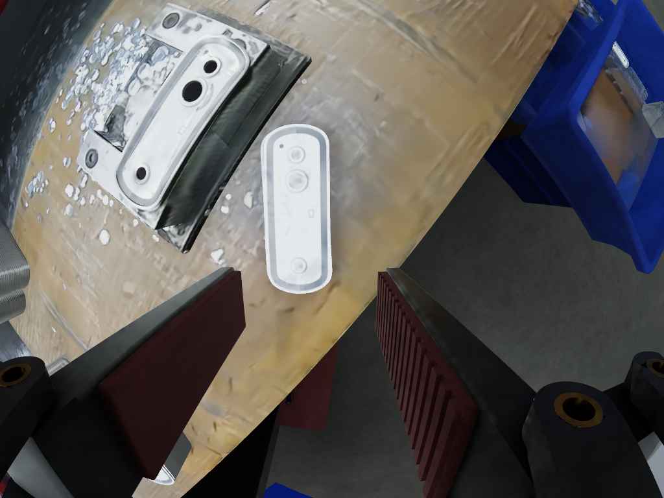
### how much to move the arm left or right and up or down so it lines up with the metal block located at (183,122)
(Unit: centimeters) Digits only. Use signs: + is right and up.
(-6.5, 7.4)

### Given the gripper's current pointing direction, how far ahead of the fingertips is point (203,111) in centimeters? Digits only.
4.1

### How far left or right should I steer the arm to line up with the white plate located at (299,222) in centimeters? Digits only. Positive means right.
-1.0

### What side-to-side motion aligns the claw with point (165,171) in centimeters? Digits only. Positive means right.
-7.6

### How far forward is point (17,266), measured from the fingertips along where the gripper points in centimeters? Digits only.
7.1

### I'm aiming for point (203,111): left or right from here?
left

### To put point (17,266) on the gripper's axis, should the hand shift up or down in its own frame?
down

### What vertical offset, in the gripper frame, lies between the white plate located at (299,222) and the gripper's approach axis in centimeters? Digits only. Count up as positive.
2.0

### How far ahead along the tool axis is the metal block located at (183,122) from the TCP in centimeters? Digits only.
3.8

